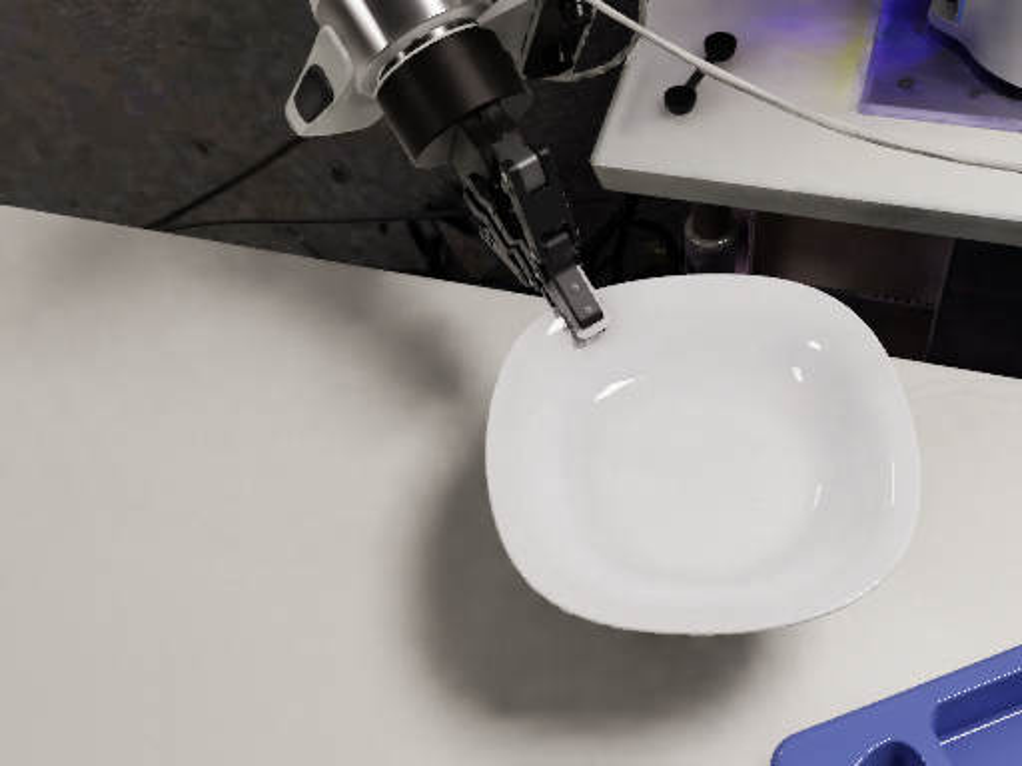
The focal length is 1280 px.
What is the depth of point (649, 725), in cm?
68.3
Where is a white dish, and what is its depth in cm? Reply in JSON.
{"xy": [807, 451], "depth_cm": 66.2}
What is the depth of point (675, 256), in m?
1.26
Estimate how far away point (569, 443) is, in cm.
67.8
